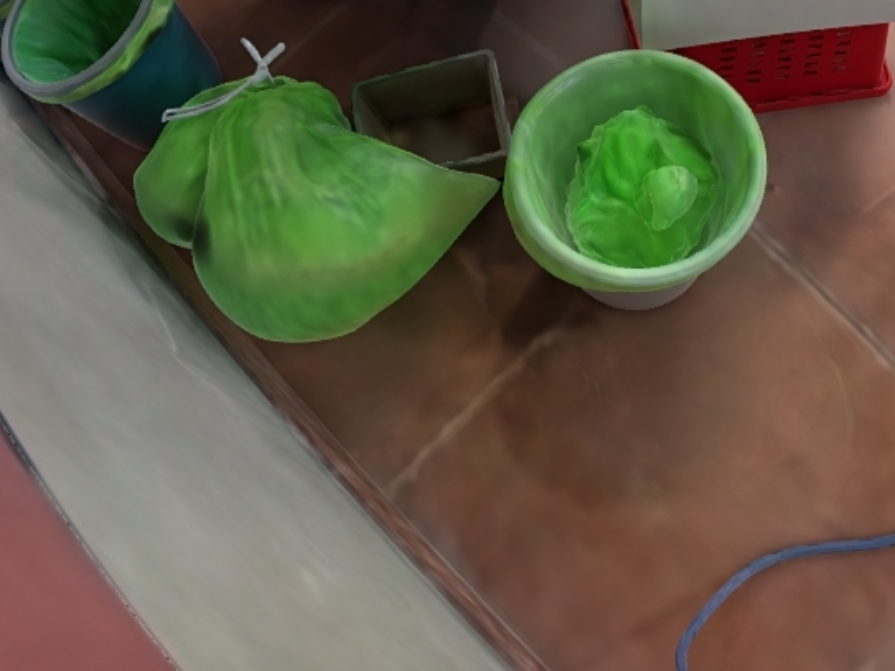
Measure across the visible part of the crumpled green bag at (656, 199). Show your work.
Actual size ~ 16.1 cm
Edge pixels: (575, 163), (705, 221)
Size in pixels = sqrt((705 - 575)**2 + (221 - 163)**2) = 142 px
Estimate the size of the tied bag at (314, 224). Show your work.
Actual size ~ 28.4 cm
Edge pixels: (208, 167), (418, 280)
Size in pixels = sqrt((418 - 208)**2 + (280 - 167)**2) = 238 px
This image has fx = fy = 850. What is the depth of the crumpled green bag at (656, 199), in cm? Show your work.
Depth = focal length * actual size / size in pixels = 850 * 16.1 / 142 = 96.4 cm
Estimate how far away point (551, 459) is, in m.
1.092
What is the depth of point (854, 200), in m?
1.076
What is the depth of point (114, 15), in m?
1.146
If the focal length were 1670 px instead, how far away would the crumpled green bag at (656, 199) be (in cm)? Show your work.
Depth = focal length * actual size / size in pixels = 1670 * 16.1 / 142 = 189.3 cm
